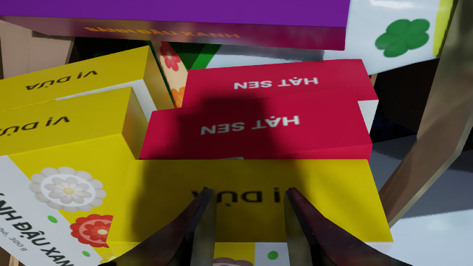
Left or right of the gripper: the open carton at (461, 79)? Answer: right
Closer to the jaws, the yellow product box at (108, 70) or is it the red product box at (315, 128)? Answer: the red product box
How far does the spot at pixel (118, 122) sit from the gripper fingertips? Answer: 0.104 m
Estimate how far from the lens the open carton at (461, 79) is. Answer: 0.233 m
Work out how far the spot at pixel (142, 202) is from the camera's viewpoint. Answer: 0.171 m
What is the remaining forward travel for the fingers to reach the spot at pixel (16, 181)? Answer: 0.041 m
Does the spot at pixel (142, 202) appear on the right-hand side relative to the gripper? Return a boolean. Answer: false
